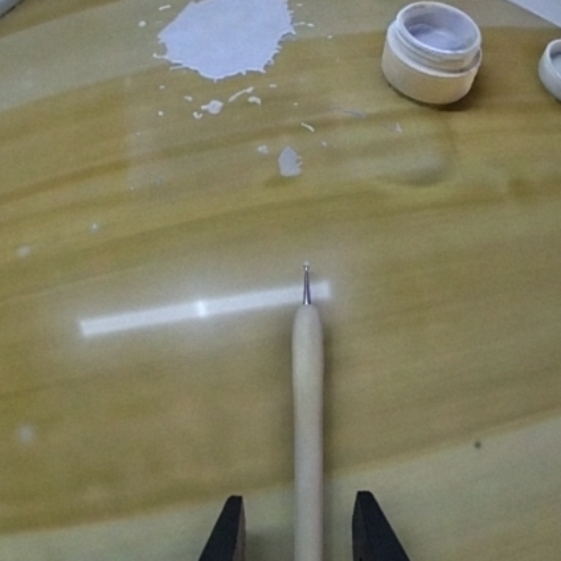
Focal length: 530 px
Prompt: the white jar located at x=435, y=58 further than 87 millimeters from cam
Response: Yes

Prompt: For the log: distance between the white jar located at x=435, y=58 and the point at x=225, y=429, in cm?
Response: Estimated: 13.5 centimeters.

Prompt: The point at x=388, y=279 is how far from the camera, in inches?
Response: Depth: 6.1 inches.

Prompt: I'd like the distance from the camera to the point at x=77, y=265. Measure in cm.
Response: Around 15.8 centimeters.

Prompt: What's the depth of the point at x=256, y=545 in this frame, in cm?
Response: Somewhere near 12.6 centimeters.

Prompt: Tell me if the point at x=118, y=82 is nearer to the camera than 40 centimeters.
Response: Yes

